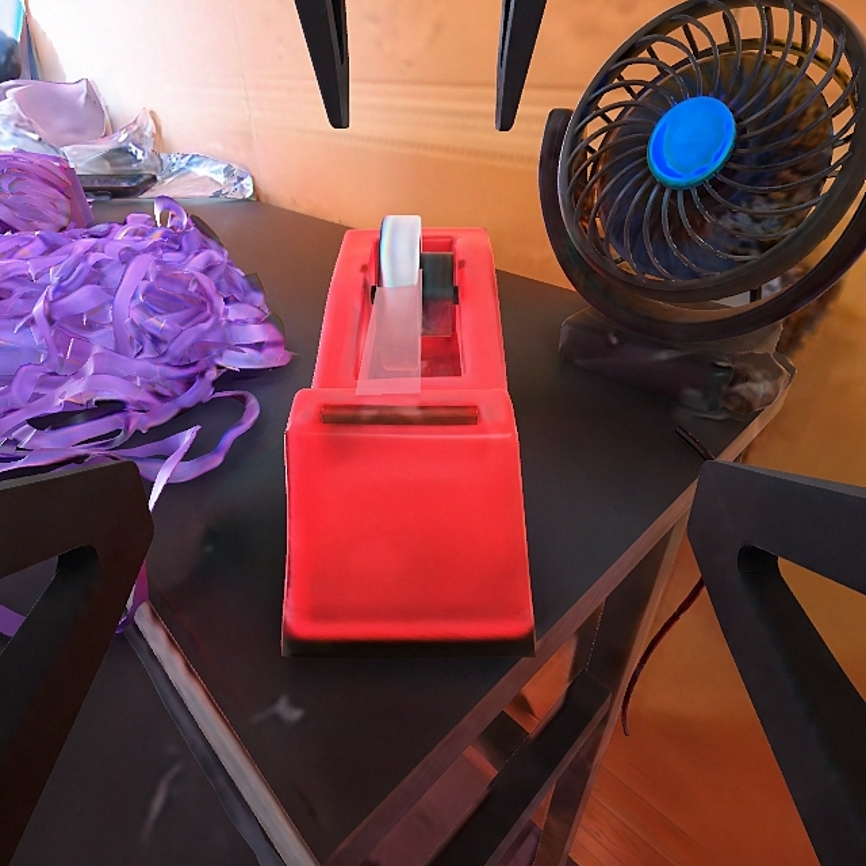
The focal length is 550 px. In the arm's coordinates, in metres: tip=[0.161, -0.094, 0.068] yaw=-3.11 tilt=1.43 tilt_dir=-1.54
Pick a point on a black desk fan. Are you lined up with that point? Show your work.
Black desk fan: at (688, 141)
Going straight down, the gripper lands at: (423, 707)
Error right in the image ≈ 0.092 m
Error up in the image ≈ 0.151 m
Image right, in the arm's axes = (cos(yaw), sin(yaw)) = (cos(-3.11), sin(-3.11)) = (-1.000, -0.032)
Image up, in the arm's axes = (-sin(yaw), cos(yaw)) = (0.032, -1.000)
Move = error right × image right + error up × image up = 0.092 × (-1.000, -0.032) + 0.151 × (0.032, -1.000) = (-0.087, -0.154) m
Target = tip + move = (0.161, -0.094) + (-0.087, -0.154) = (0.074, -0.248) m
Distance to move = √((-0.087)² + (-0.154)²) = 0.177 m
Lined up (within 0.02 m)? 0.177 ≥ 0.02, so no
